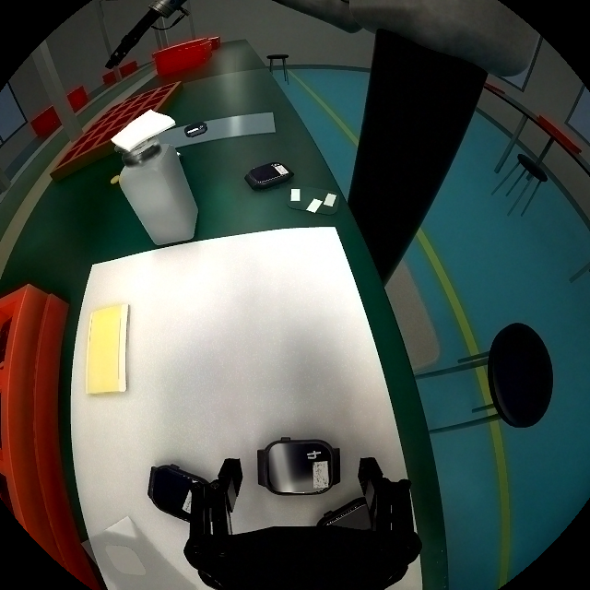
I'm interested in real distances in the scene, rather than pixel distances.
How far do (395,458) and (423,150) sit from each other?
0.292m

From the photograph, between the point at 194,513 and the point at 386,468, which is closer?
the point at 194,513

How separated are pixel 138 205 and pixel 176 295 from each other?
0.092 meters

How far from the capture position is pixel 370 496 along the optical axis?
0.095m

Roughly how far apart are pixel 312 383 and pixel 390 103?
275mm

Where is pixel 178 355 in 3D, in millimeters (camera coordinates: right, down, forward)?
(-95, 49, 182)

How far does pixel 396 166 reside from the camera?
241 millimetres

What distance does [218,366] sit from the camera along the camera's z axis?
0.588ft

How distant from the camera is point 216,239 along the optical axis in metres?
0.237

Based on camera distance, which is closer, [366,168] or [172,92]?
[366,168]

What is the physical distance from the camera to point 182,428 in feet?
0.510

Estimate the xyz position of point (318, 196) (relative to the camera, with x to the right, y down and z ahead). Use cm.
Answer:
(2.7, -11.2, 26.5)

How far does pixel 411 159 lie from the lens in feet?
0.739

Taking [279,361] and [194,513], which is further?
[279,361]

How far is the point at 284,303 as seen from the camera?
0.668 ft

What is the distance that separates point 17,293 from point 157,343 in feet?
0.606

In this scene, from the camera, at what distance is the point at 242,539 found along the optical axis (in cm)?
6.0

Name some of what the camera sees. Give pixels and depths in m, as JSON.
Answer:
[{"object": "pale yellow card", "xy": [103, 357], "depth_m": 0.173}, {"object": "black smartwatch", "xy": [315, 463], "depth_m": 0.135}, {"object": "grey bottle", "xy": [148, 172], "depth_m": 0.158}, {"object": "red tray", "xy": [44, 354], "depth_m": 0.152}]
